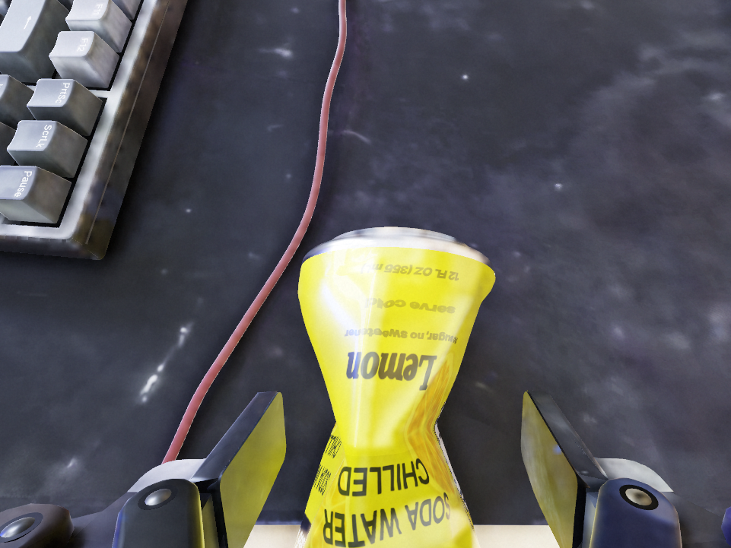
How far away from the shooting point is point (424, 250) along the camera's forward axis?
4.01 inches

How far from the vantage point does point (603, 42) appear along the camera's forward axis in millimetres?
220

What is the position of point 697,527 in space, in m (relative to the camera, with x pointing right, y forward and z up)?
(0.058, 0.058, -0.044)

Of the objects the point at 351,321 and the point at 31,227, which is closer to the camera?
the point at 351,321

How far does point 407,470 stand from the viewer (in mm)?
85

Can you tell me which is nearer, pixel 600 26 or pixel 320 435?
pixel 320 435

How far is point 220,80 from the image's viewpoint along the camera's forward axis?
0.687ft

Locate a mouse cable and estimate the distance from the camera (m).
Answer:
(332, 77), 0.194 m

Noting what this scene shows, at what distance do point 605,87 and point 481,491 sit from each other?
22.6cm

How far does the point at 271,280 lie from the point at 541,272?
0.124 meters

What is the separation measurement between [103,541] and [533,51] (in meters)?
0.271

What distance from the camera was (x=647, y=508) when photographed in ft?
0.188

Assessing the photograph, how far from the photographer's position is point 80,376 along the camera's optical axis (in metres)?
0.163

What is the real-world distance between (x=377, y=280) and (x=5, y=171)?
0.460 ft

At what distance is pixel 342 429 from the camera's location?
86 mm

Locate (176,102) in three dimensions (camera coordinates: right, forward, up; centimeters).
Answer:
(-9.0, 20.5, 8.4)

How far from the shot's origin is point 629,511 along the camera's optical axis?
0.187ft

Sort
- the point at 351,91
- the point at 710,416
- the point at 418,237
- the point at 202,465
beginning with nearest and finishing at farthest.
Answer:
the point at 202,465, the point at 418,237, the point at 710,416, the point at 351,91
